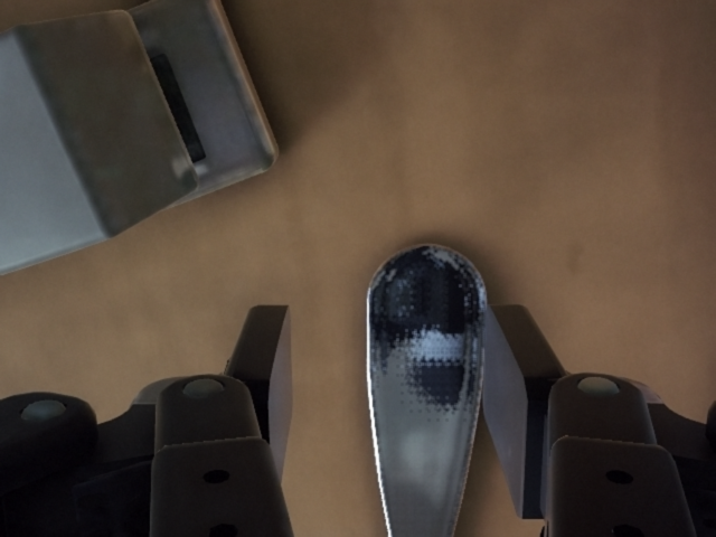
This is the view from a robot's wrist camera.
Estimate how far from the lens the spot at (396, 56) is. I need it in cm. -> The depth is 16.9 cm.
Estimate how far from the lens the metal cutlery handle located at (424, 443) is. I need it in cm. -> The depth is 18.5 cm.
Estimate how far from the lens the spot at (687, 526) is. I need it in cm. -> The depth is 6.9 cm.
